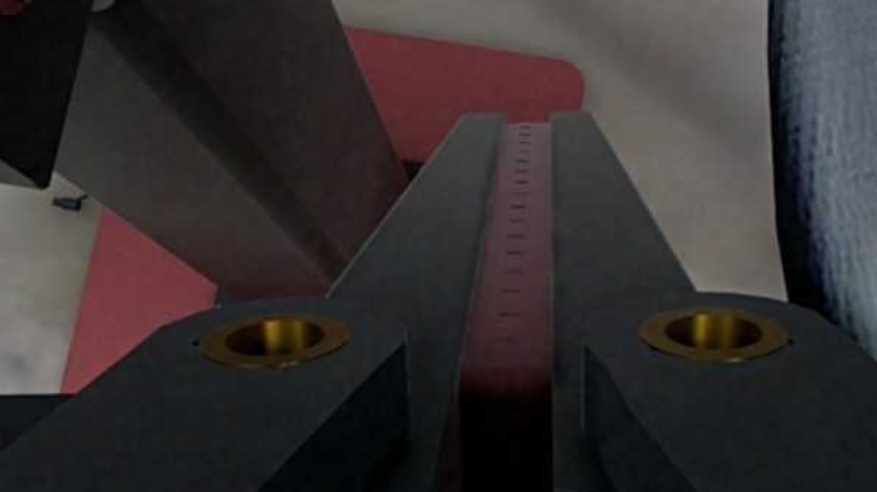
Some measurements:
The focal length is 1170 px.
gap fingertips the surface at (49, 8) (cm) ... 33
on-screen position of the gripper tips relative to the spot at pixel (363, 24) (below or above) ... below
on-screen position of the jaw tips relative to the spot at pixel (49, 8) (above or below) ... below
